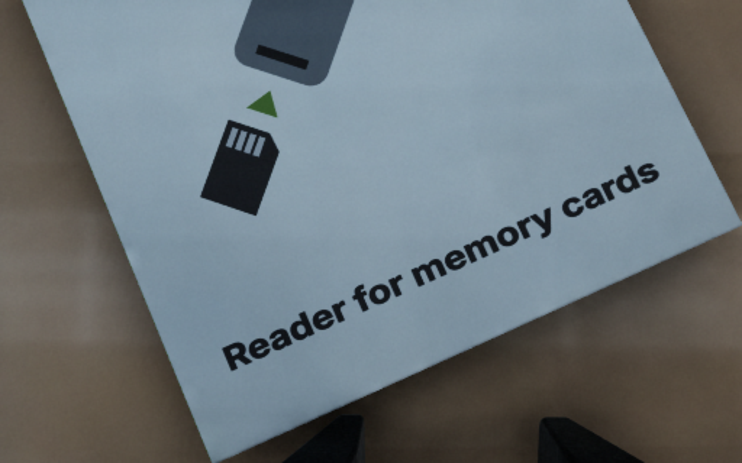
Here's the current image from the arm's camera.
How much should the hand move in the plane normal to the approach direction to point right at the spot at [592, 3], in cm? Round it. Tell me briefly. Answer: Shift 2 centimetres right and 7 centimetres up.
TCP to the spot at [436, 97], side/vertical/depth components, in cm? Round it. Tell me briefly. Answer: Roughly 0 centimetres left, 5 centimetres up and 1 centimetre forward.
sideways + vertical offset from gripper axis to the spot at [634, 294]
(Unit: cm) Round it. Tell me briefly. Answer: Move the gripper 3 centimetres right and 2 centimetres up.
